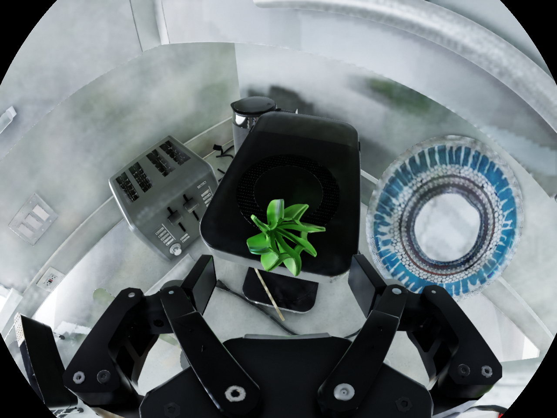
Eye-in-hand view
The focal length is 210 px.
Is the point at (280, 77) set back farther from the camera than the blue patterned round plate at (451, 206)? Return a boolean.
true
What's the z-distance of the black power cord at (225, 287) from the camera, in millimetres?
477 mm
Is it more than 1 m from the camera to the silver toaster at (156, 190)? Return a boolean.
false
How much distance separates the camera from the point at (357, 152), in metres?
0.279 m
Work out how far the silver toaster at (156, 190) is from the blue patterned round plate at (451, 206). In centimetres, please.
68.0 cm
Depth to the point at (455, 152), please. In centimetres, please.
33.0 cm
